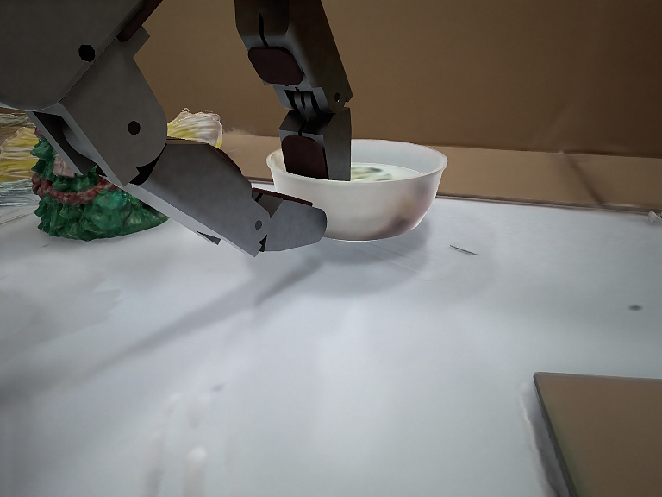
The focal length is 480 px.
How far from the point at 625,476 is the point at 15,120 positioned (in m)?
0.829

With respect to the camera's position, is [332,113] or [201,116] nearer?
[332,113]

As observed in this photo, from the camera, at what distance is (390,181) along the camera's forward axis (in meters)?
0.274

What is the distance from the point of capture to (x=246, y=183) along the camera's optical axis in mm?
225

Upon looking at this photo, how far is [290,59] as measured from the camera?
235mm

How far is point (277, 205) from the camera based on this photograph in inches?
9.88

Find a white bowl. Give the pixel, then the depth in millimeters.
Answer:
(413, 195), 290 millimeters

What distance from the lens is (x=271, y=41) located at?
235 millimetres

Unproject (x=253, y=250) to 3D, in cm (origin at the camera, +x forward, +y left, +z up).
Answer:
(24.0, 3.9, -0.1)

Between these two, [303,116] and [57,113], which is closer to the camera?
[57,113]

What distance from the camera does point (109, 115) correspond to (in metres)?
0.165

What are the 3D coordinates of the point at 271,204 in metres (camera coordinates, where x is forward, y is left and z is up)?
(0.253, 0.032, 0.023)

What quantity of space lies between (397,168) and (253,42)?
6.16 inches

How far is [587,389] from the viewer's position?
0.194m

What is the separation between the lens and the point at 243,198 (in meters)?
0.226

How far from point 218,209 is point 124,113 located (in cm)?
5.9

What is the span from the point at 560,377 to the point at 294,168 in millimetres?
180

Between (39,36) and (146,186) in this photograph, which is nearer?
(39,36)
